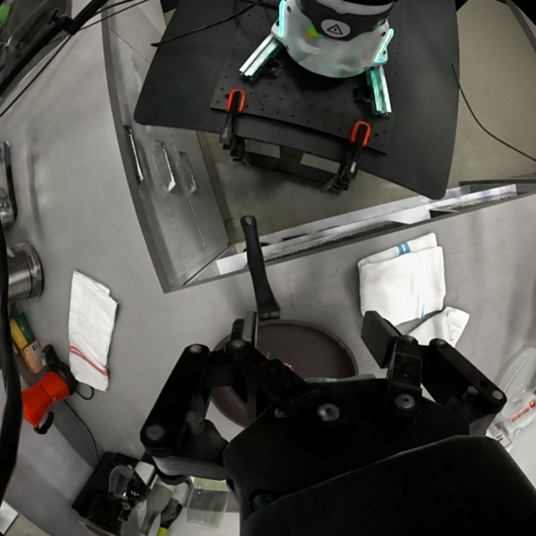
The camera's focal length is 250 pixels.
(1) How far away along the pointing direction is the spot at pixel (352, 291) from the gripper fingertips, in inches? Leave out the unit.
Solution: 11
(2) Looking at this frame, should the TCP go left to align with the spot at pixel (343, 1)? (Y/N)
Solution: N.
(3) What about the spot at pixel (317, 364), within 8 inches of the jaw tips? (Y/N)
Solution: N.
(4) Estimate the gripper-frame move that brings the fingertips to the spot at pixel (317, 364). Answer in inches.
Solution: right by 4, down by 10 and forward by 11
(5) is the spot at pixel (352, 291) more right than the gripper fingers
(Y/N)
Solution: Y.
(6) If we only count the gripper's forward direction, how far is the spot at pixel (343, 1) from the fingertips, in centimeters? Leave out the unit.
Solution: 5
